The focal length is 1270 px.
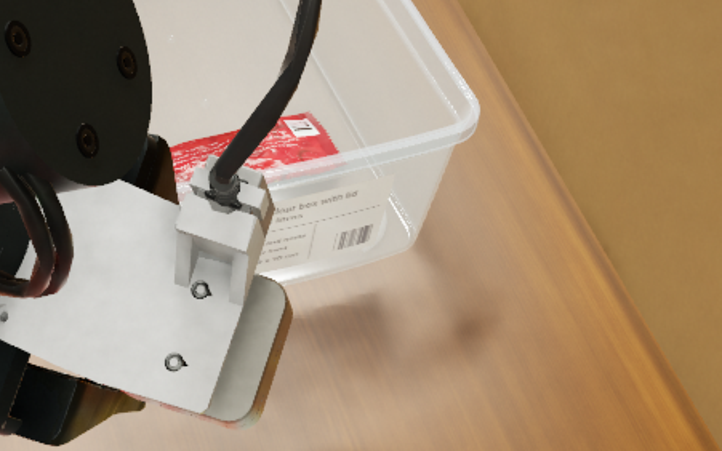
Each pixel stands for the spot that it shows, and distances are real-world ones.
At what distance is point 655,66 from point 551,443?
19.2 cm

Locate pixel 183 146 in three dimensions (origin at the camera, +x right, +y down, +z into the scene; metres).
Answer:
(-0.099, -0.044, 0.710)

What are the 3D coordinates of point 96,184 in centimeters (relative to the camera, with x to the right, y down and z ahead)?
(-5.4, -0.8, 26.0)

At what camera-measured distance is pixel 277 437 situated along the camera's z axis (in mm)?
599

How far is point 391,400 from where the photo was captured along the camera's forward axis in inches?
24.49

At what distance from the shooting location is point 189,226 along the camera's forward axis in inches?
12.38

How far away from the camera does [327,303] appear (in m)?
0.660

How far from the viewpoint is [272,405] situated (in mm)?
612

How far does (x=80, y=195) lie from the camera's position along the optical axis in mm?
347

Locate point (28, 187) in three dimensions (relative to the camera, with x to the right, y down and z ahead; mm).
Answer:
(-66, -7, 251)

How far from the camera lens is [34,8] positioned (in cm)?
25.0

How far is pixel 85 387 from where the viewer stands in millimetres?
374

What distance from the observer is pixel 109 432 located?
0.590 m
